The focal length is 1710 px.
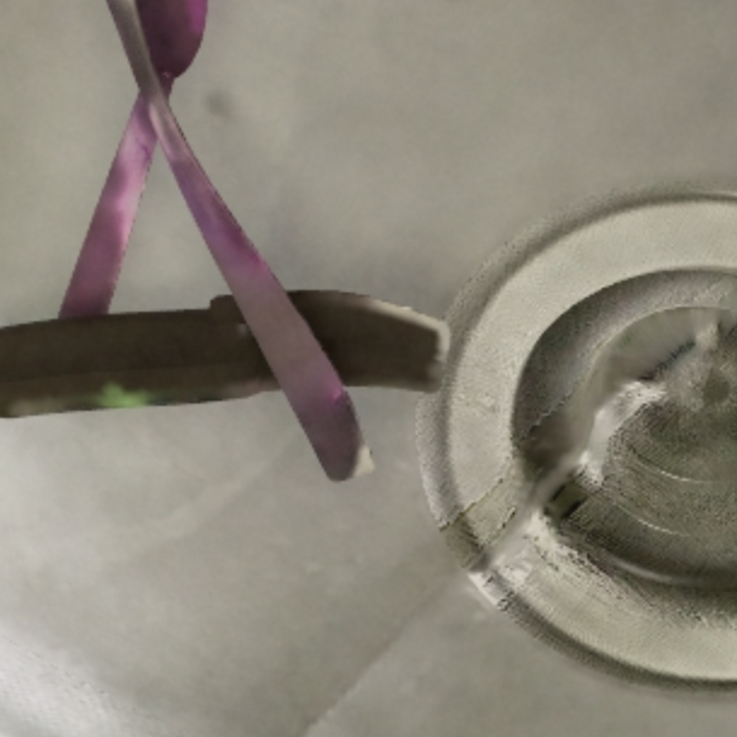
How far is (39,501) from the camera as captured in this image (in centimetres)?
42.2

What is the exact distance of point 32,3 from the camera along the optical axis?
1.215 ft

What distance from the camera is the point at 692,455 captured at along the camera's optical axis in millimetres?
417

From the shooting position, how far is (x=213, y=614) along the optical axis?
0.423 m

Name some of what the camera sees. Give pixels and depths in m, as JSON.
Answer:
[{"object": "knife", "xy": [134, 349], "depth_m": 0.385}]

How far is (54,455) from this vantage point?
0.416m

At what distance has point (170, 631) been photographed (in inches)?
16.83

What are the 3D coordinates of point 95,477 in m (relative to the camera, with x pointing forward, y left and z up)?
(0.416, 0.066, -0.026)

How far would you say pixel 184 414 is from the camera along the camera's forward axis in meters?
0.404

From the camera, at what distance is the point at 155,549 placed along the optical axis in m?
0.420

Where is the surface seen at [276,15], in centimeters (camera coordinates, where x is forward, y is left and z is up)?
(36.0, 1.9, 7.4)

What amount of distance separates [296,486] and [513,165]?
9.6 centimetres

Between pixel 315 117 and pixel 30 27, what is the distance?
0.065 m
